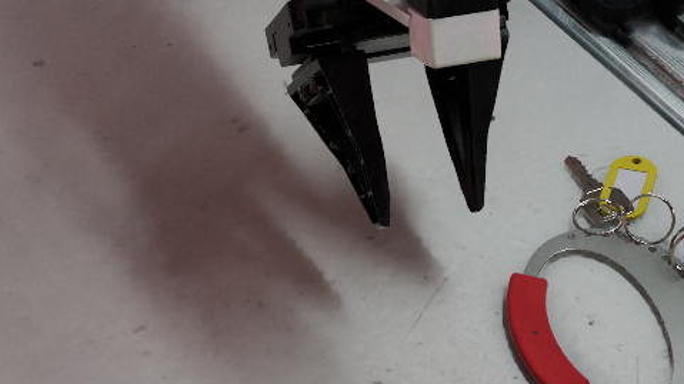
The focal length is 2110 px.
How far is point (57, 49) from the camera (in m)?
1.106
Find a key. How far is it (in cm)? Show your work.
Location: (624, 186)
Edges: (580, 184), (654, 184)
Span in pixels = 654 - 580 = 74 px
Real span ≈ 3.5 cm
Distance = focal length * real span / span in pixels = 2110 * 3.5 / 74 = 99.8 cm
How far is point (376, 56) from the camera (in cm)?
95.4
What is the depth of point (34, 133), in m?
1.052
